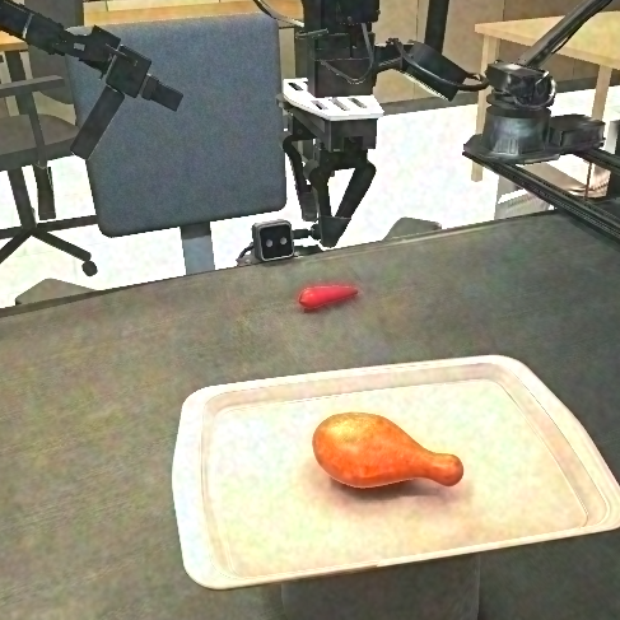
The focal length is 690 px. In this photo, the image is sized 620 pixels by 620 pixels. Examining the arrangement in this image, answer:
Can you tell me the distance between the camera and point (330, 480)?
1.219 ft

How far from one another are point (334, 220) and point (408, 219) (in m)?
0.679

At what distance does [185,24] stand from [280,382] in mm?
1086

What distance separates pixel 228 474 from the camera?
1.240ft

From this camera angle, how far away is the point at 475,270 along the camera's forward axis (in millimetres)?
824

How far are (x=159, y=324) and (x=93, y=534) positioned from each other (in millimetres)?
288

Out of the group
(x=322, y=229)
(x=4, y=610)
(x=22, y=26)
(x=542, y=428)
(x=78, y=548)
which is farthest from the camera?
(x=22, y=26)

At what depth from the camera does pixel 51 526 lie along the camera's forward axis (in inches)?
19.60

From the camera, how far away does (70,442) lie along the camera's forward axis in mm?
577

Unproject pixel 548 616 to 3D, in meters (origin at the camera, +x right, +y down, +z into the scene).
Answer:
(0.146, 0.189, 0.424)

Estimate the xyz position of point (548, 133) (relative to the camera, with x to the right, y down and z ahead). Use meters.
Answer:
(0.382, -0.284, 1.117)

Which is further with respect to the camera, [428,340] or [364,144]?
[428,340]

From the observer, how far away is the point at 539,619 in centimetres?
42.2

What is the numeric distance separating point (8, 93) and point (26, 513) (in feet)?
6.259

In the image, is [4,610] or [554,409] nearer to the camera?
[554,409]

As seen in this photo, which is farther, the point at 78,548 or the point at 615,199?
the point at 615,199

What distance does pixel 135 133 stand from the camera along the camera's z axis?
1.373 m

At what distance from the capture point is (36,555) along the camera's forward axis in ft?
1.559

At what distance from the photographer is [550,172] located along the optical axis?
59.61 inches

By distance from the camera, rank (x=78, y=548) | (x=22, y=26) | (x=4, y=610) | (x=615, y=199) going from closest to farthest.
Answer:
(x=4, y=610), (x=78, y=548), (x=22, y=26), (x=615, y=199)

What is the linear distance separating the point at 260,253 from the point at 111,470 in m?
0.368

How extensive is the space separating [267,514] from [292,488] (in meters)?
0.022

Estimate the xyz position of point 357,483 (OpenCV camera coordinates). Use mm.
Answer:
(24, 87, 348)
